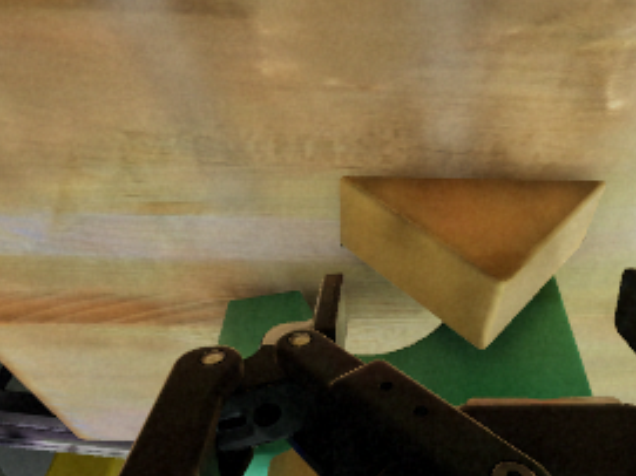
the triangle block near (x=475, y=266) camera depth - 0.146m
estimated 3D distance, the triangle block near (x=475, y=266) to point (x=623, y=195) - 0.079m
straight-line distance point (x=526, y=80) to point (x=587, y=97) - 0.022m
point (x=585, y=287) distance to camera - 0.214m
